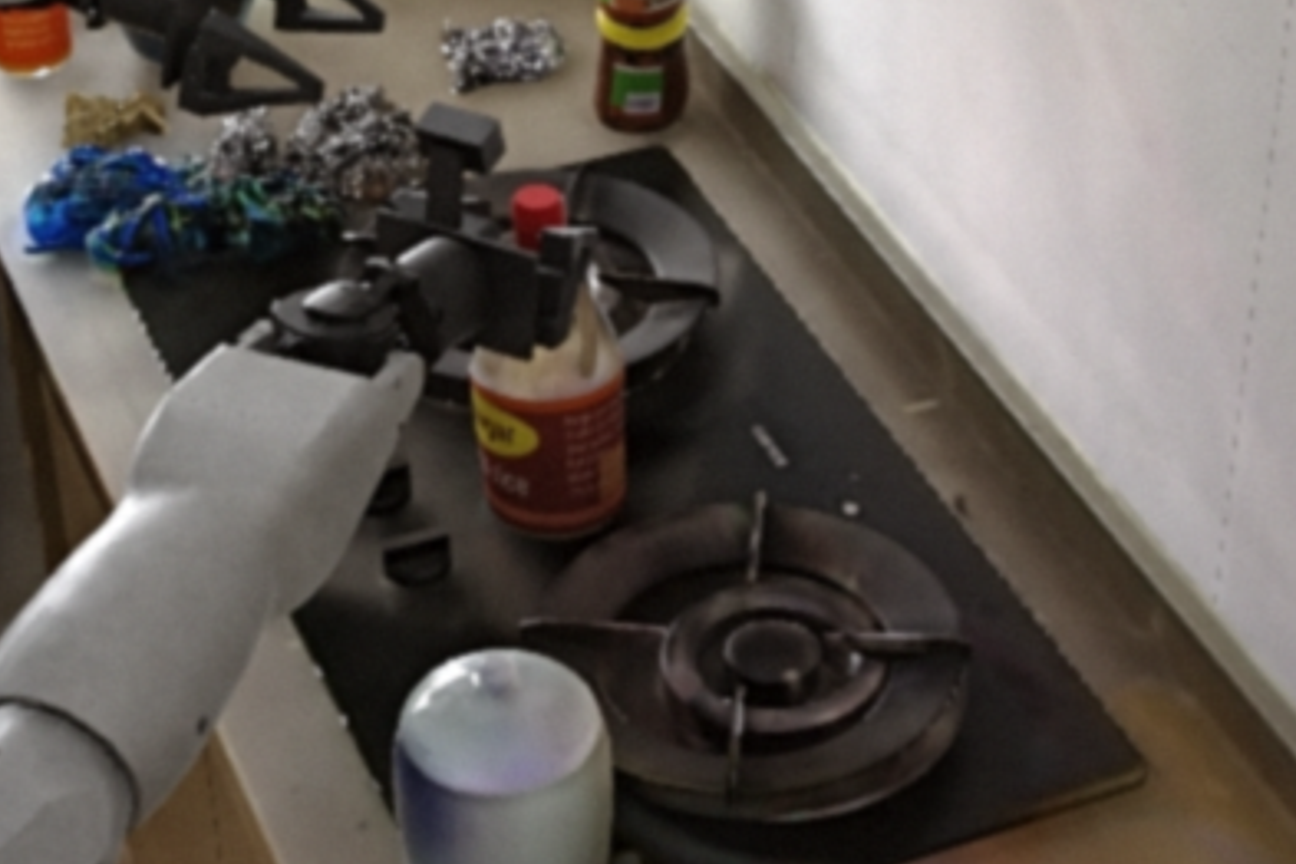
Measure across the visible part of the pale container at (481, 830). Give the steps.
Actual span ≈ 11.3 cm
Endpoints: (399, 837), (612, 820)
Span in the image = √((612 − 399)² + (837 − 820)²) = 214 px
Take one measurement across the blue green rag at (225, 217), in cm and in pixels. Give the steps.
Actual span ≈ 21.8 cm
Endpoints: (26, 204), (342, 225)
Span in the image = √((342 − 26)² + (225 − 204)²) = 317 px
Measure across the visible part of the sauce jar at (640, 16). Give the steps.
Actual span ≈ 6.6 cm
Endpoints: (597, 16), (689, 16)
Span in the image = 689 − 597 = 92 px
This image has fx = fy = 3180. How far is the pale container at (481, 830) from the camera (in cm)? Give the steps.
Depth = focal length × actual span ÷ span in the image = 3180 × 11.3 ÷ 214 = 167.9 cm
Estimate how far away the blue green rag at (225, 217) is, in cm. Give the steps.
Depth = focal length × actual span ÷ span in the image = 3180 × 21.8 ÷ 317 = 218.7 cm
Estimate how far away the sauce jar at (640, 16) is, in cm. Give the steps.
Depth = focal length × actual span ÷ span in the image = 3180 × 6.6 ÷ 92 = 228.1 cm
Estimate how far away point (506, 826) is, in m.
1.643
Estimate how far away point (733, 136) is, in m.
2.351
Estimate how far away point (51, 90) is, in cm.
237.1
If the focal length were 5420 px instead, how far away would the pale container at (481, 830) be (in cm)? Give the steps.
Depth = focal length × actual span ÷ span in the image = 5420 × 11.3 ÷ 214 = 286.2 cm
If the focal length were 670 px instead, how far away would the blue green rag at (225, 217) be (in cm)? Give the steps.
Depth = focal length × actual span ÷ span in the image = 670 × 21.8 ÷ 317 = 46.1 cm
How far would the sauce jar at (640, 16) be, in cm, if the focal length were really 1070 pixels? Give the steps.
Depth = focal length × actual span ÷ span in the image = 1070 × 6.6 ÷ 92 = 76.8 cm
